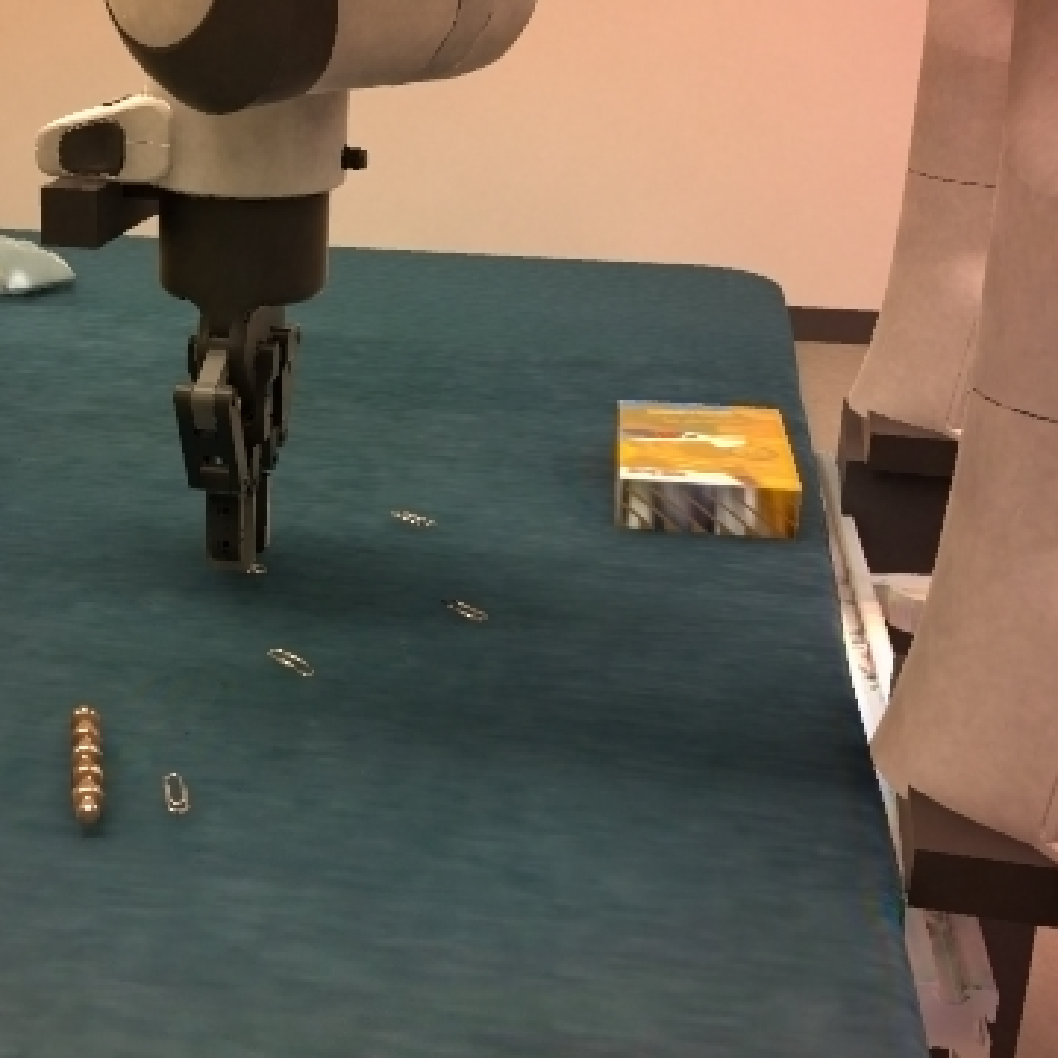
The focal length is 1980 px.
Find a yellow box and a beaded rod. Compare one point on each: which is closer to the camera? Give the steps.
Yellow box: at (730, 448), depth ≈ 103.4 cm
Beaded rod: at (89, 736), depth ≈ 72.9 cm
Depths: 72.9 < 103.4
Closer to the camera: beaded rod
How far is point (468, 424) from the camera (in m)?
1.164
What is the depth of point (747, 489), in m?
0.973
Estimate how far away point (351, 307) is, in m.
1.453
